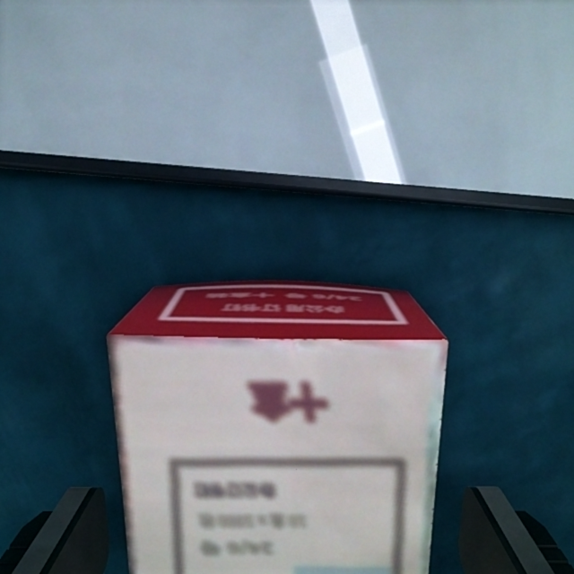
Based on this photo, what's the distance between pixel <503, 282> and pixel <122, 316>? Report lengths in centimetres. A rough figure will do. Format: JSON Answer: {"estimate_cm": 10}
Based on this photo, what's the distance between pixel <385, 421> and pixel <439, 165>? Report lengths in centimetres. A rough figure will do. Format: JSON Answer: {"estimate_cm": 6}
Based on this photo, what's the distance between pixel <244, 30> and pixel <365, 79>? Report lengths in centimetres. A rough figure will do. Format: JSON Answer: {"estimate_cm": 3}
